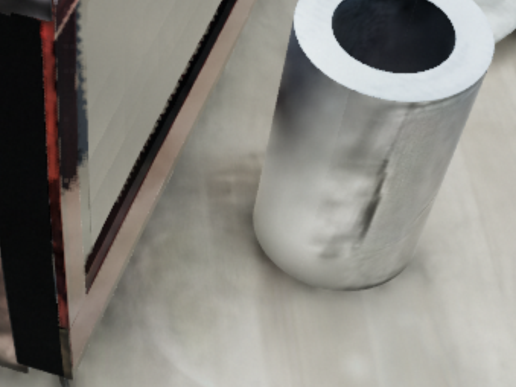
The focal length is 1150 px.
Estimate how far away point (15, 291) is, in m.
0.54
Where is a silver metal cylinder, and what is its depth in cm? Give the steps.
Pixel: (355, 105)
Opposite edges: (278, 93), (450, 161)
Apparent span = sqrt((450 - 278)^2 + (161 - 93)^2) = 185 px
Real span: about 9.7 cm
Depth = focal length * real span / apparent span = 1150 * 9.7 / 185 = 60.3 cm
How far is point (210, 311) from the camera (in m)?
0.66
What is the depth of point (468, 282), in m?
0.68
